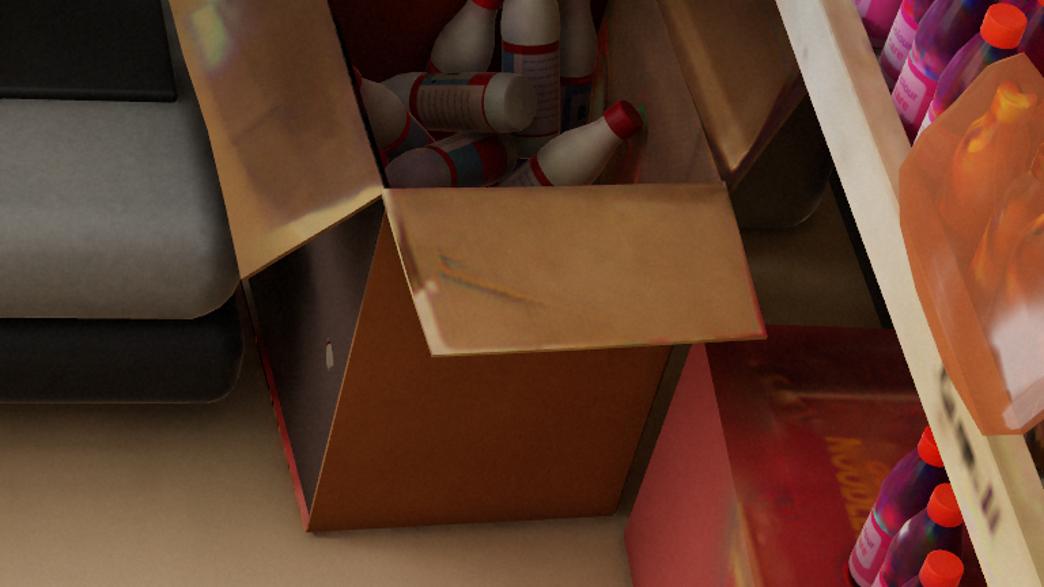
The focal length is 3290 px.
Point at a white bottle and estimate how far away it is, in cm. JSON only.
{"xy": [430, 98], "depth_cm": 222.7}
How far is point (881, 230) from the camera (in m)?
1.815
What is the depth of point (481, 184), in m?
2.224
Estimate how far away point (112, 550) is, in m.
2.172
